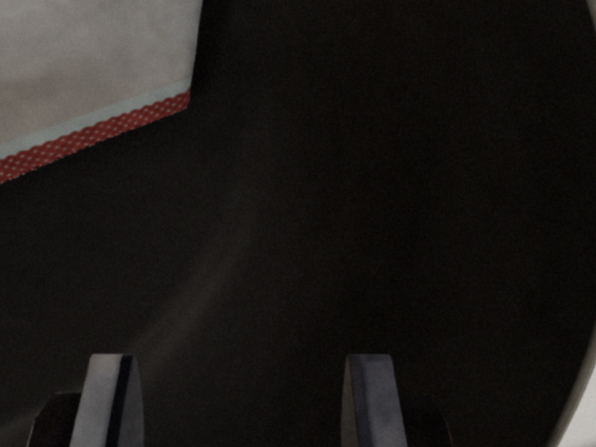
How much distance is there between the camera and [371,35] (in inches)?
7.46

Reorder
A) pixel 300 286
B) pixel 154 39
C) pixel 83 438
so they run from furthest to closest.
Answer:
pixel 300 286, pixel 154 39, pixel 83 438

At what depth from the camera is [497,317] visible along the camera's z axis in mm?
174

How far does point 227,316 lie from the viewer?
0.248m

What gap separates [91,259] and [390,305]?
0.080 meters

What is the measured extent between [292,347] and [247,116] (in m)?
0.063

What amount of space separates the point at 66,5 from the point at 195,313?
112 mm

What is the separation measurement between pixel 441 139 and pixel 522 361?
46mm

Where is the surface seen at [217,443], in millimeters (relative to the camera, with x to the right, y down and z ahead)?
(-22, 61, 243)

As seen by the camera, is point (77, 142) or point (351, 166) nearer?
point (77, 142)

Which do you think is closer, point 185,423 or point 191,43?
point 191,43

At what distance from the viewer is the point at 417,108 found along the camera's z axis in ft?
0.606

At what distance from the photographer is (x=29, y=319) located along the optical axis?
0.764 ft

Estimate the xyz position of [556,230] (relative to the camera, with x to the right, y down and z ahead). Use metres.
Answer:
(0.044, 0.001, 0.151)

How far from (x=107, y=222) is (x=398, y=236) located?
0.075 m

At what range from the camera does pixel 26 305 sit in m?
0.230

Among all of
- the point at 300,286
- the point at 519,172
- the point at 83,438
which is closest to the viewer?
the point at 83,438

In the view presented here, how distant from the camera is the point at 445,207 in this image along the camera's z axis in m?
0.185

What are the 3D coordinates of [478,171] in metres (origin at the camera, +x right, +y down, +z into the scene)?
(0.034, -0.010, 0.169)

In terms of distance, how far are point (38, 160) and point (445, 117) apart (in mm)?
87

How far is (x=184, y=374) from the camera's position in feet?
0.828

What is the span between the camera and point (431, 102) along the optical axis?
17.8 centimetres

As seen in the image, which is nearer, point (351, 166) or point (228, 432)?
point (351, 166)
